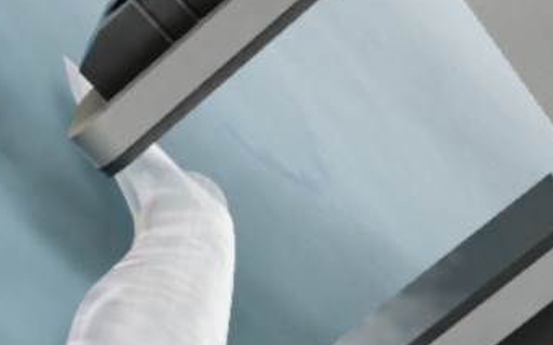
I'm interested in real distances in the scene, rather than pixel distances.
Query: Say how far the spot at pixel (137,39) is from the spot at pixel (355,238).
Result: Approx. 15.7 centimeters.
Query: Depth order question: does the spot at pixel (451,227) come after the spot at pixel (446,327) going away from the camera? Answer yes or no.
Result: Yes.
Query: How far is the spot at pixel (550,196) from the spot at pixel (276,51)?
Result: Approx. 19.5 centimeters.
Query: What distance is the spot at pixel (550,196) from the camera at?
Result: Approx. 41.5 centimeters.
